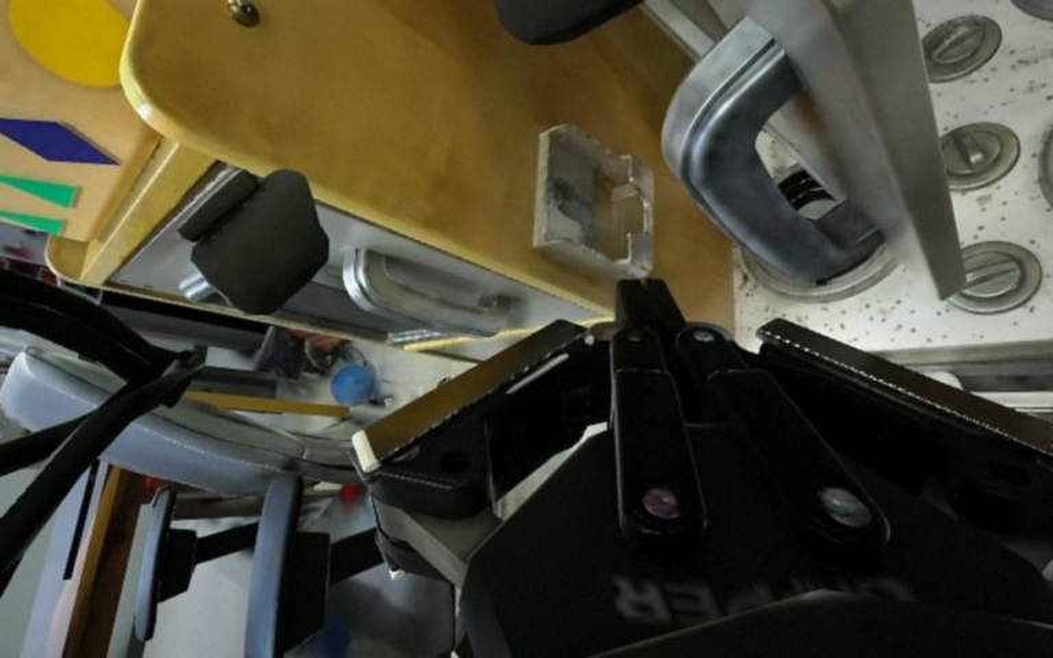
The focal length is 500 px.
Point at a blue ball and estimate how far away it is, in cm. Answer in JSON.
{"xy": [344, 383], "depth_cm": 184.3}
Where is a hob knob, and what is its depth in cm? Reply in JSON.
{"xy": [983, 267], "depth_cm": 34.2}
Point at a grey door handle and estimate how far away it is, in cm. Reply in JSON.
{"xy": [823, 58], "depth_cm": 8.0}
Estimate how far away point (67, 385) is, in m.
0.59
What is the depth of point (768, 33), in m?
0.10
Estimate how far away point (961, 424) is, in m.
0.09
